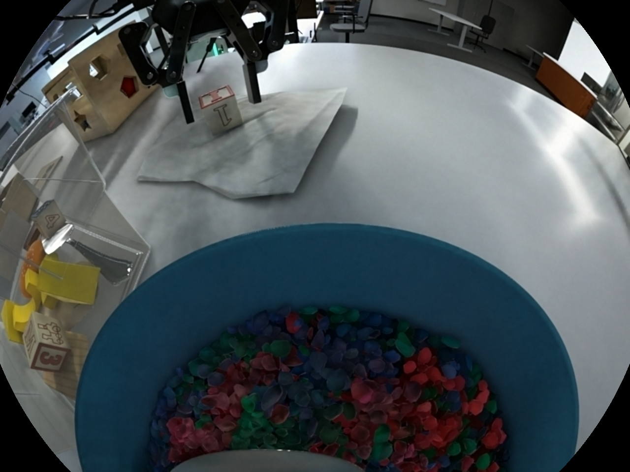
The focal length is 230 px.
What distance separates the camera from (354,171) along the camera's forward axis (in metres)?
0.156

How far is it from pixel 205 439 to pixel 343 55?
40.9cm

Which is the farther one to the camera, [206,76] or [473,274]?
[206,76]

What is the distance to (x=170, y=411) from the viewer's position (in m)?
0.063

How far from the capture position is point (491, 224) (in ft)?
0.429

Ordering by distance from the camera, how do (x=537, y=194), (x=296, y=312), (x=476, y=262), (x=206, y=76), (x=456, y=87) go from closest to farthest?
(x=476, y=262) → (x=296, y=312) → (x=537, y=194) → (x=456, y=87) → (x=206, y=76)

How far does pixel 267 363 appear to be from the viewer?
2.69 inches

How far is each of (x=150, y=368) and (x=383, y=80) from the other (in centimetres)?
31.9

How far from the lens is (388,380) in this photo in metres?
0.066

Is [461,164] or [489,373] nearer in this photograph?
[489,373]

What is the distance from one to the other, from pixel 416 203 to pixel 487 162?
3.82 inches

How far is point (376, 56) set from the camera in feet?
0.899

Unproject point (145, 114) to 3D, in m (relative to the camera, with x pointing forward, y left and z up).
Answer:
(0.241, 0.242, 0.174)

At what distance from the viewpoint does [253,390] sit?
0.211ft

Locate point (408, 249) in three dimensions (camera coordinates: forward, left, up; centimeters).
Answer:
(6.0, -2.5, -0.4)

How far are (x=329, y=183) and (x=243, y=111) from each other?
12.2cm

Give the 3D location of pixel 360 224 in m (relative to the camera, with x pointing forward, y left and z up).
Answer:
(0.060, -0.012, 0.003)

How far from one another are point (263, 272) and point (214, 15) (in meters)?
0.193

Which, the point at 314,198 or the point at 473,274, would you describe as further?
the point at 314,198

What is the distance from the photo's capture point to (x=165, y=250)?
135mm

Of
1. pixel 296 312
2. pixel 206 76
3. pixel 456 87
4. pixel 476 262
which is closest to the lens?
pixel 476 262

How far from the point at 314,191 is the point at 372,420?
0.422 ft

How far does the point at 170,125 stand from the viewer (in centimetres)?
19.2
